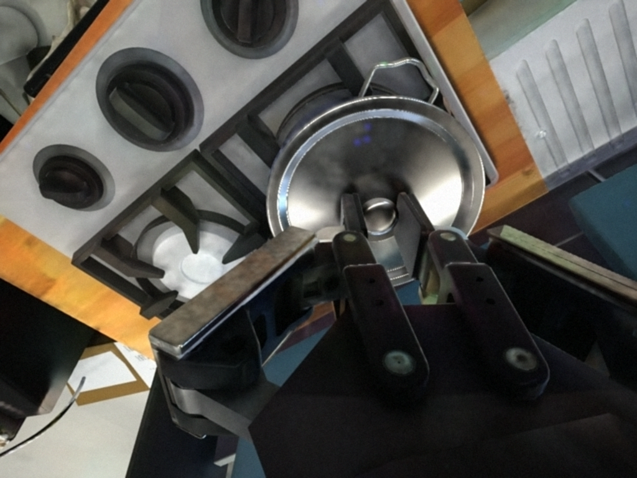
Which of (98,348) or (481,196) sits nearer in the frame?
(481,196)

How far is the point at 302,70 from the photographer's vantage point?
0.208 m

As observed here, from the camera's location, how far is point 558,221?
0.271 meters

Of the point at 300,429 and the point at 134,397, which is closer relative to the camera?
the point at 300,429

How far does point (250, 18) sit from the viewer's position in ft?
0.601

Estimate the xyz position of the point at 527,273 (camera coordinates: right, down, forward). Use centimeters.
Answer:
(6.4, 1.1, 11.7)

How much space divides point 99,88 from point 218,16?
0.273ft

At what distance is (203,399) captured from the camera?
0.086 metres

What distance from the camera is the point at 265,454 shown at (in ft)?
0.233

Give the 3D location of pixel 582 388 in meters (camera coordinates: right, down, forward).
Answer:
(0.055, 0.031, 0.080)

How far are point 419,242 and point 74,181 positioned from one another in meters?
0.221

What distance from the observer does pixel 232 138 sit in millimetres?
242

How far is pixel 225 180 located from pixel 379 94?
113 mm

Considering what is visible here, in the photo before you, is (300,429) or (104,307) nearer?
(300,429)

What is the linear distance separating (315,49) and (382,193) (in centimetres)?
9.5

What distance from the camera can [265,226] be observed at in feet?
0.894

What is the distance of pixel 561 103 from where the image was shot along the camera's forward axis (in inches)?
9.89
